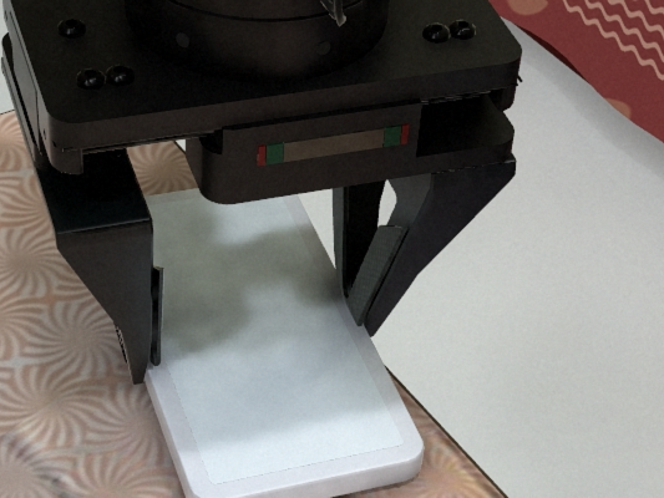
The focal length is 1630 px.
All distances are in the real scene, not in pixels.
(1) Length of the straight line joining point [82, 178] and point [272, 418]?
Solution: 7.8 cm
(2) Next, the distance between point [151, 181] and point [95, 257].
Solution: 12.6 cm
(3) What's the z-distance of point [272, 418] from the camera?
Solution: 38.7 cm
